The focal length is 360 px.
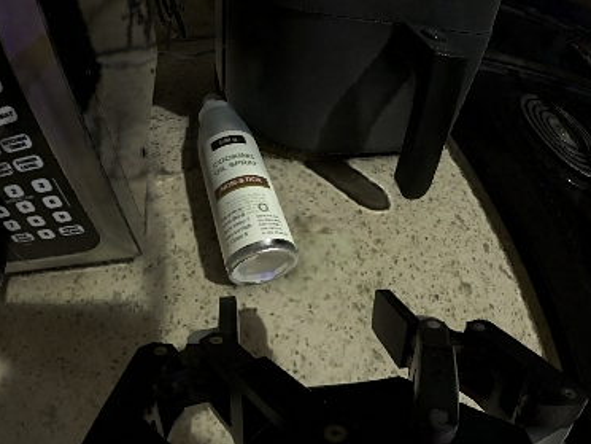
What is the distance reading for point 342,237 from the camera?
0.306 meters

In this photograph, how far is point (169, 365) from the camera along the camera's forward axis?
97 millimetres

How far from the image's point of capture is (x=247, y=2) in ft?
0.797

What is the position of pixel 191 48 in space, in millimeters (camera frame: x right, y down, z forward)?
(-144, -257, 467)

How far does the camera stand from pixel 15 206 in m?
0.160

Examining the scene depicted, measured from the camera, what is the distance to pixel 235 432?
0.308 ft

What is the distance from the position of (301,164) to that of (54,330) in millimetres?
269

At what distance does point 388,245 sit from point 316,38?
18.0 centimetres

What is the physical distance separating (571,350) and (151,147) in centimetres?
46.6

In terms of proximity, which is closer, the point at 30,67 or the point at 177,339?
the point at 30,67

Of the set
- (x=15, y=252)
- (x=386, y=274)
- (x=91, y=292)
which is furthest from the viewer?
(x=386, y=274)

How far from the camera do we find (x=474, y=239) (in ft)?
1.073

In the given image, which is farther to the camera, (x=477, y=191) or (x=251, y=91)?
(x=477, y=191)

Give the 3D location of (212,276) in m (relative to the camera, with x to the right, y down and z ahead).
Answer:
(-0.065, 0.042, 0.271)

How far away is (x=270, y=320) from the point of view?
0.841 feet

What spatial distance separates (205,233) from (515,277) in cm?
30.0

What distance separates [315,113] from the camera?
0.975ft
